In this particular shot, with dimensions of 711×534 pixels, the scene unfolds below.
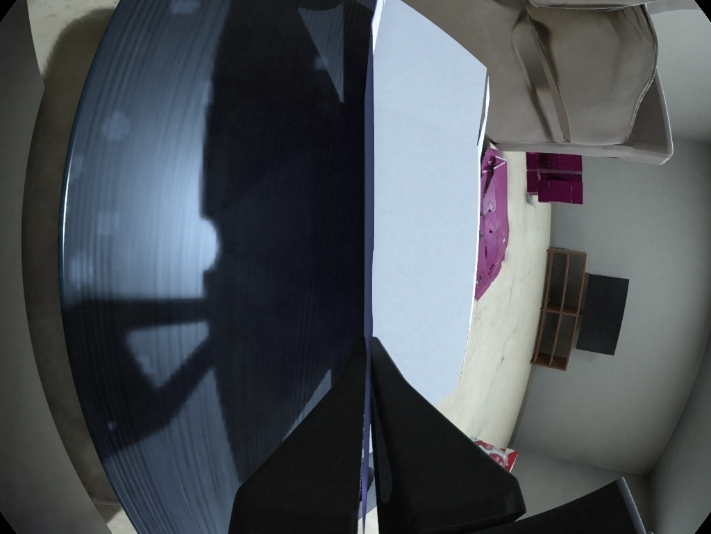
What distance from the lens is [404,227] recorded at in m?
0.18

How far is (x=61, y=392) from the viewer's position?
177 millimetres

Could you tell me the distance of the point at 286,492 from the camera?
3.6 centimetres

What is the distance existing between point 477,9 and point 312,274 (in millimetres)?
406

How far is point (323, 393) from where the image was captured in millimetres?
183

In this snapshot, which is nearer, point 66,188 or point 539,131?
point 66,188

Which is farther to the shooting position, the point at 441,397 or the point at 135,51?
the point at 441,397

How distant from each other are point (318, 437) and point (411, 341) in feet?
0.52

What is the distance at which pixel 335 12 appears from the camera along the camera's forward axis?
127 mm

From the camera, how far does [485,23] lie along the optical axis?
294 millimetres

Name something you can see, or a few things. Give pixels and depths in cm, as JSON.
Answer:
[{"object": "cardboard box blank", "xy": [405, 149], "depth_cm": 16.8}]

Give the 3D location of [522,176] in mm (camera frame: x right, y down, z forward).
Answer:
(996, -541, 1526)

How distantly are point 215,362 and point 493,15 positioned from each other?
48.3cm

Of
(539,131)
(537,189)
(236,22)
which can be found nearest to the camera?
(236,22)

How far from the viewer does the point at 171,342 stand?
10.6 centimetres

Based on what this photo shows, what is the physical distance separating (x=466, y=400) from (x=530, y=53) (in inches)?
48.23

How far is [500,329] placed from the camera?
1.41 metres

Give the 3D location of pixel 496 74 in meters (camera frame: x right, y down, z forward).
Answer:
(0.265, -0.363, 0.434)
